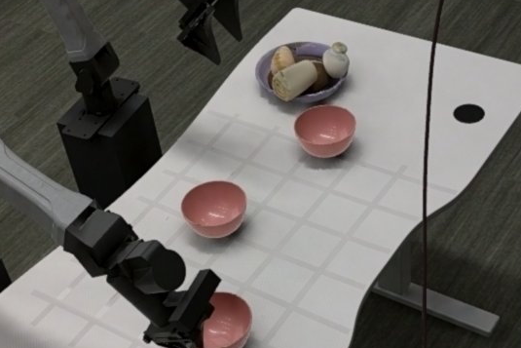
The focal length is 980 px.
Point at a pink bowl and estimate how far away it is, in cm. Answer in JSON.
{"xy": [201, 203], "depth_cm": 175.5}
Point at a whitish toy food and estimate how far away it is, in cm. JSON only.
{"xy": [336, 57], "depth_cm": 193.6}
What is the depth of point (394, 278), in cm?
242.9
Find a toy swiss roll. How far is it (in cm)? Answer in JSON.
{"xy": [301, 81], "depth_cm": 190.0}
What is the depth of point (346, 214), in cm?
173.0
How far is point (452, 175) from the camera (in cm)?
176.9
